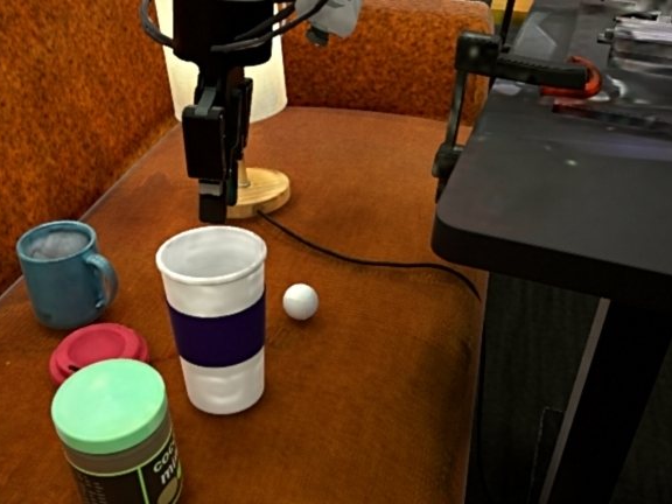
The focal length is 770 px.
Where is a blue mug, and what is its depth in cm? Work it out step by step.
Location: (67, 277)
Edge pixels: (55, 221), (83, 325)
Size in the image = sqrt((83 - 55)^2 + (325 - 221)^2) = 108 px
Real size: about 11.4 cm
Depth = focal length * real size / size in the image = 770 * 11.4 / 108 = 81.3 cm
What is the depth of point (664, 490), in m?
1.20
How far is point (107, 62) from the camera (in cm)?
117.7
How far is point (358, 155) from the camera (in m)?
1.18
